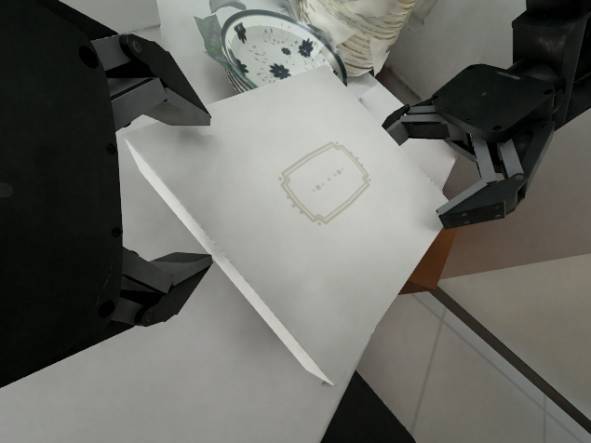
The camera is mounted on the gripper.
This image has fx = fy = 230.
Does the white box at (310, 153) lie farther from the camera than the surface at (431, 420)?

no

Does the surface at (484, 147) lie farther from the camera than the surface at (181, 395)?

no

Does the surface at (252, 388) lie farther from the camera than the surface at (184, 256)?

yes

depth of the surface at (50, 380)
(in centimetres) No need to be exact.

about 19 centimeters

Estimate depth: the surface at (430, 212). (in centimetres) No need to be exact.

about 20 centimeters

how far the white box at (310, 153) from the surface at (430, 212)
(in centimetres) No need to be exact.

about 12 centimeters

